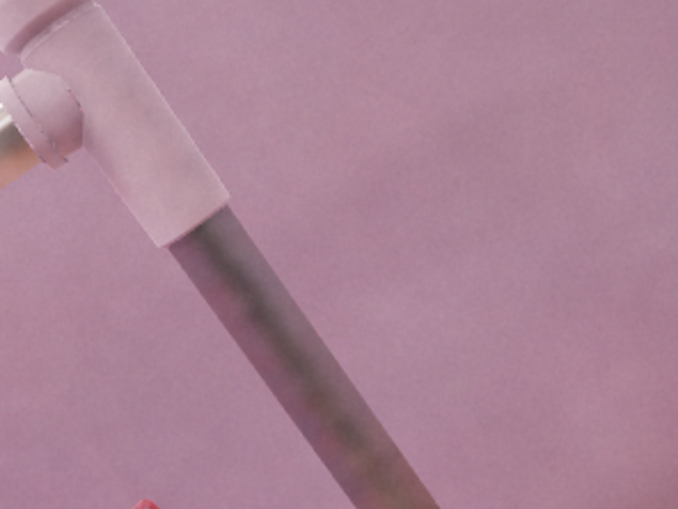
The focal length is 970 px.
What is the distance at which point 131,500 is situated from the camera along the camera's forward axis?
55.3cm

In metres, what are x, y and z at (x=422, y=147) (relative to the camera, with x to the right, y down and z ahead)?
(0.045, -0.058, 0.557)

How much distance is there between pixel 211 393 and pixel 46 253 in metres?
0.124

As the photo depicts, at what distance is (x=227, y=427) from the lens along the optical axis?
0.557m

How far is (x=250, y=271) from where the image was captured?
259 millimetres

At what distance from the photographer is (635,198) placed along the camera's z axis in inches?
22.70

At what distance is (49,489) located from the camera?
54.5 centimetres

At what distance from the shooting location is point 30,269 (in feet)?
1.748

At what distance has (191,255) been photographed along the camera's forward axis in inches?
10.10

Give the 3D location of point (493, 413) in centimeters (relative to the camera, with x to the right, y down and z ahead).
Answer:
(9.0, 9.4, 57.8)

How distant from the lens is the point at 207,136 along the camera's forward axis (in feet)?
1.772

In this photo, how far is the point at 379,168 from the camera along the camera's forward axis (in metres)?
0.555

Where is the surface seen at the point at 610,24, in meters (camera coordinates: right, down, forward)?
(0.146, -0.124, 0.565)
